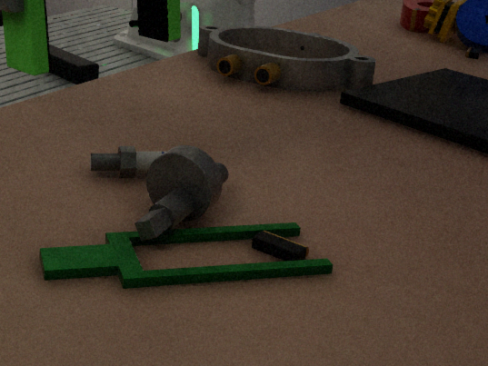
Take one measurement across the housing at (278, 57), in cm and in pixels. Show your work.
Real span ≈ 15.7 cm
Opposite edges: (198, 47), (374, 71)
Span in pixels = √((374 − 198)² + (71 − 47)²) = 178 px
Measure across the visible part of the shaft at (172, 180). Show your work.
Real span ≈ 3.6 cm
Opposite edges: (161, 155), (191, 220)
Span in pixels = √((191 − 161)² + (220 − 155)²) = 72 px
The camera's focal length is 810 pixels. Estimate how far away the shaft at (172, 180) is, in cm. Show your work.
Depth = focal length × real span / span in pixels = 810 × 3.6 / 72 = 40.5 cm
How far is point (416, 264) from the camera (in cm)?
37.8
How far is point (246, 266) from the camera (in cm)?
35.7
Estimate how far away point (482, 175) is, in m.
0.489
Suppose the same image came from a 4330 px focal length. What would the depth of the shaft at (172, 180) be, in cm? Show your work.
Depth = focal length × real span / span in pixels = 4330 × 3.6 / 72 = 216.5 cm
